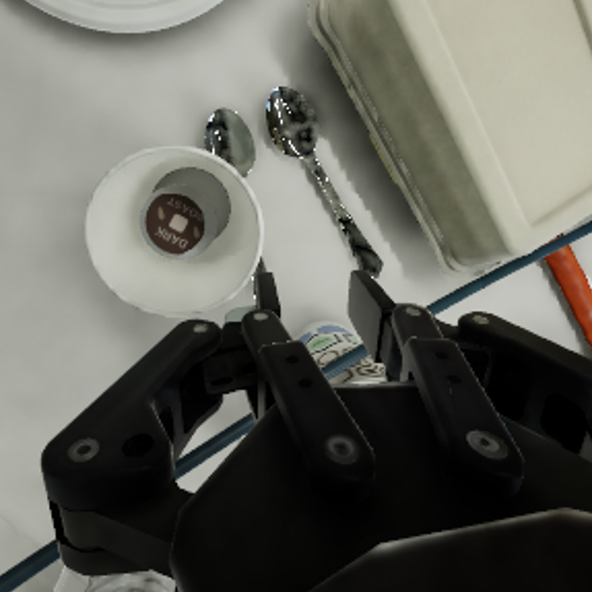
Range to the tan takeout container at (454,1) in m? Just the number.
0.212

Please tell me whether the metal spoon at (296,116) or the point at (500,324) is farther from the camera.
metal spoon at (296,116)

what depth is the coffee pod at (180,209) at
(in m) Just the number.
0.245

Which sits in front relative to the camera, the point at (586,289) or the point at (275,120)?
point at (275,120)

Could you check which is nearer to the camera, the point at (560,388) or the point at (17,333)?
point at (560,388)

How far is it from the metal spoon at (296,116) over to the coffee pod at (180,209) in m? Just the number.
0.114

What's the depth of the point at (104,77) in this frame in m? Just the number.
0.250

